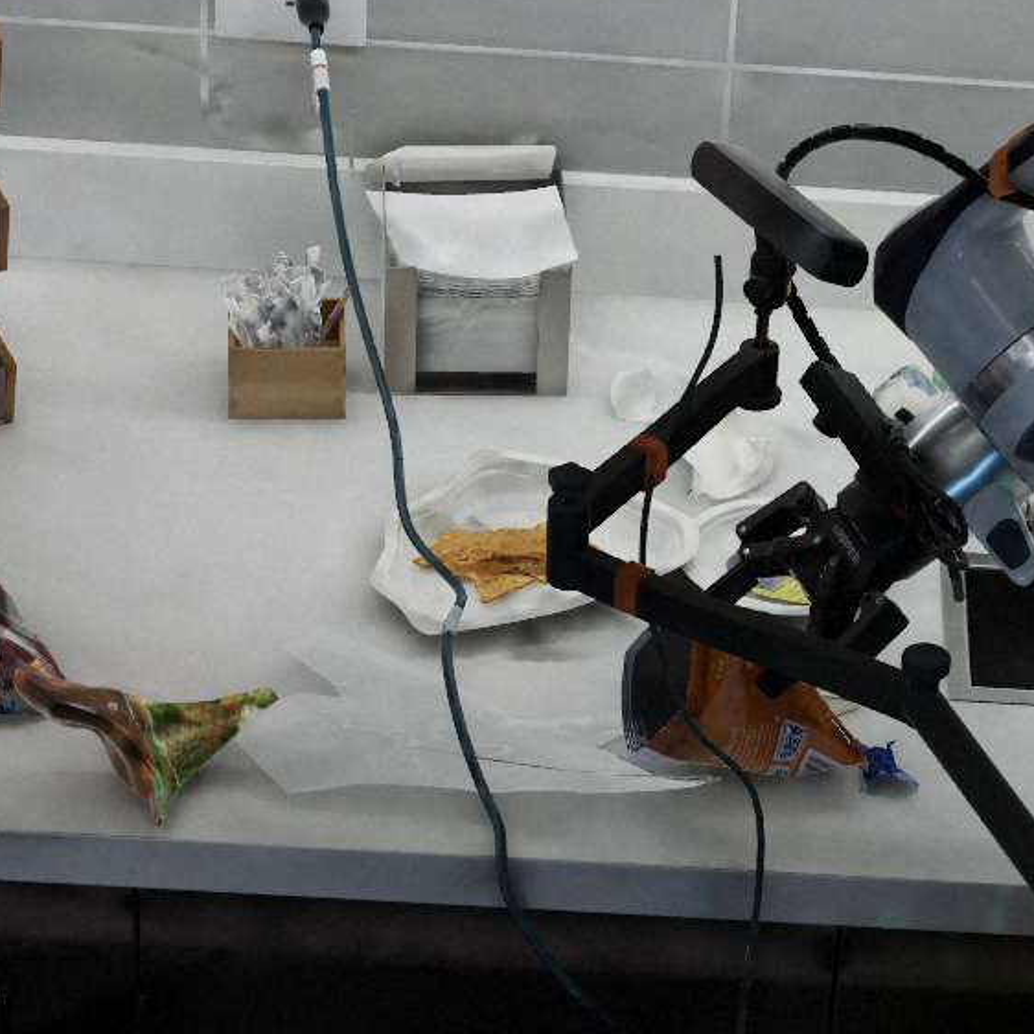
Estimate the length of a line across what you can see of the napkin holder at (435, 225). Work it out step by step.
Physical size ≈ 14.2 cm
Edges: (381, 271), (572, 271)
Size in the image = 572 - 381 = 191 px
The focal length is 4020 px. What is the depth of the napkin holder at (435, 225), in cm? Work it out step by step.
Distance = focal length · physical size / size in the image = 4020 · 14.2 / 191 = 298.9 cm
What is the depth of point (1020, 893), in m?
2.60
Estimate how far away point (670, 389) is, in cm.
309.0
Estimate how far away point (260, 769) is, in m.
2.64
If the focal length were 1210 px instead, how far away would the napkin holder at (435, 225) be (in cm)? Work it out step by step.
Distance = focal length · physical size / size in the image = 1210 · 14.2 / 191 = 90.0 cm
